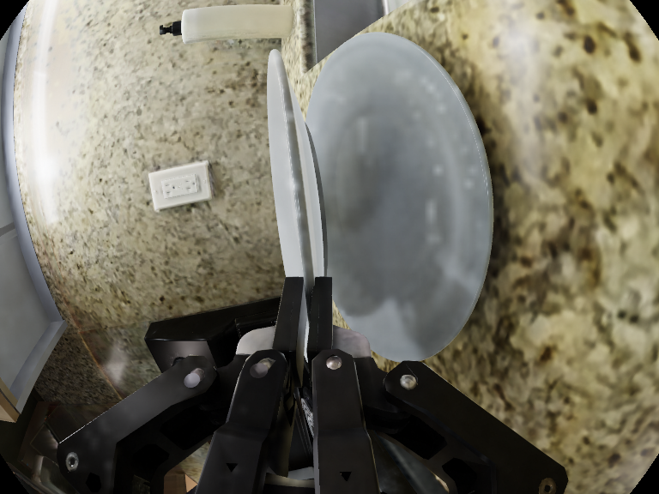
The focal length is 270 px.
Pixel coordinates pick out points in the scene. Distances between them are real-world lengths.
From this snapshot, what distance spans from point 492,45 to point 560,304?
12.5cm

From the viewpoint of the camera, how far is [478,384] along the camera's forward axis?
13.9 centimetres

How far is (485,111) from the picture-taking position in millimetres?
106

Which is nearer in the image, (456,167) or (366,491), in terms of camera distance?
(366,491)

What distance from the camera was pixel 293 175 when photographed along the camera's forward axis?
87mm

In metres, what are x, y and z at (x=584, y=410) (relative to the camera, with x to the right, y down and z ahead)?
(0.119, 0.077, 0.067)

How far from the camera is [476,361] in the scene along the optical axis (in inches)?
5.51

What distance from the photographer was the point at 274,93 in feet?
0.617

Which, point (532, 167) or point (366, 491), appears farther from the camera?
point (532, 167)

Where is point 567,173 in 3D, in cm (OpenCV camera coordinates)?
(9.6, -3.0, 7.5)

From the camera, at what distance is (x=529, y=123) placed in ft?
0.280

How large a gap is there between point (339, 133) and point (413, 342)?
0.198 m

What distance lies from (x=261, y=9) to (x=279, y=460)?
1.606ft

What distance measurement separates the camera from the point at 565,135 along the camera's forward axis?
0.071 m

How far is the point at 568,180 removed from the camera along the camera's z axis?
2.96 inches

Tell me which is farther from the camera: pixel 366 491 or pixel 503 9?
pixel 503 9

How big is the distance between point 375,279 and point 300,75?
1.012ft
